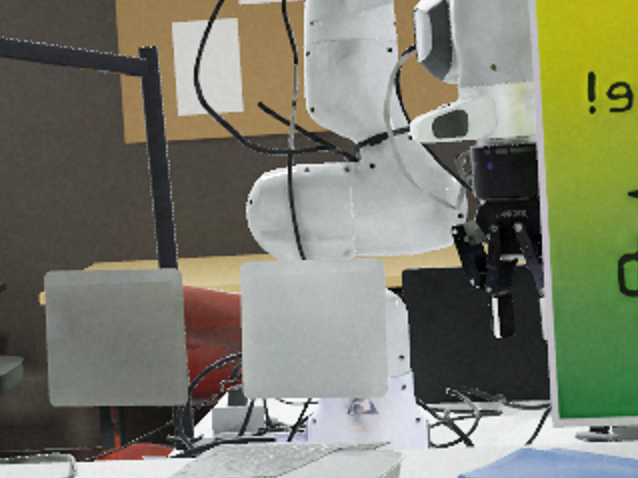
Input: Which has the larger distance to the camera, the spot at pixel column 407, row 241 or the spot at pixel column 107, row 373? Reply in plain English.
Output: Of the spot at pixel column 407, row 241 and the spot at pixel column 107, row 373, the one sitting further away is the spot at pixel column 407, row 241.
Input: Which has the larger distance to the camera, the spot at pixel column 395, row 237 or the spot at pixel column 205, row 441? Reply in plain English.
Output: Of the spot at pixel column 395, row 237 and the spot at pixel column 205, row 441, the one sitting further away is the spot at pixel column 205, row 441.
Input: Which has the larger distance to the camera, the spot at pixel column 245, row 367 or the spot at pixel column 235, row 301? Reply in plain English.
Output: Of the spot at pixel column 245, row 367 and the spot at pixel column 235, row 301, the one sitting further away is the spot at pixel column 235, row 301.
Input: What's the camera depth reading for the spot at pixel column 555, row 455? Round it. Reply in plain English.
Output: As far as I can tell, the spot at pixel column 555, row 455 is 1.5 meters from the camera.
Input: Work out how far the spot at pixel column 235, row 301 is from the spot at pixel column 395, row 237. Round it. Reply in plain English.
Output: The direct distance between the spot at pixel column 235, row 301 and the spot at pixel column 395, row 237 works out to 1.5 meters.
